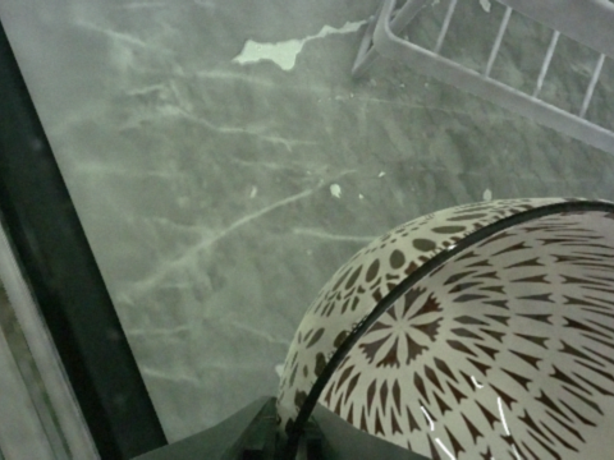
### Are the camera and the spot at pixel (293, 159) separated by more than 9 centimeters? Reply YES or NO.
YES

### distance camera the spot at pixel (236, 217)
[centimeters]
19.2 centimeters

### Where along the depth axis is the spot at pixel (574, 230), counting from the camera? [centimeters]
9.1 centimeters

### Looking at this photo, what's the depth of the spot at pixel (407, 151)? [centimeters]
20.8 centimeters

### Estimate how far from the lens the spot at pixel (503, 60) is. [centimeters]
21.7 centimeters

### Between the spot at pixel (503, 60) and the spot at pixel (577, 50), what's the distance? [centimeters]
5.2 centimeters

